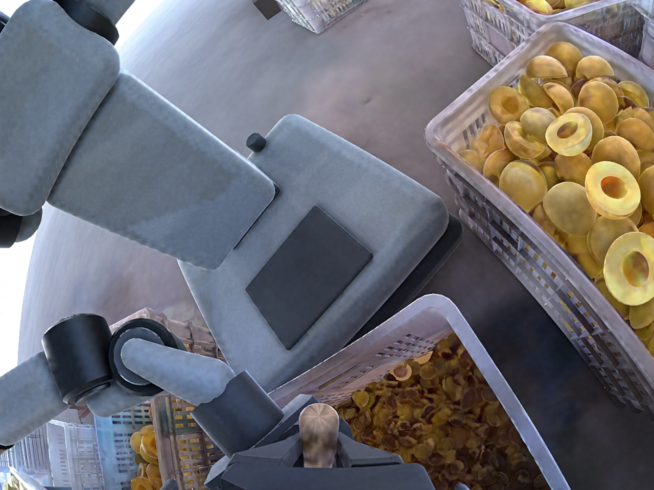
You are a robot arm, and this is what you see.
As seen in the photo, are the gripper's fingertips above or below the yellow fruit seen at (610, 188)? below
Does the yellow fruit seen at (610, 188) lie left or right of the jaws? right
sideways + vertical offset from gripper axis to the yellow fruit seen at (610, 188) right: 31.6 cm and up: 18.3 cm
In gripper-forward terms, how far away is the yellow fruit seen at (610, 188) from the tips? 7.4 cm
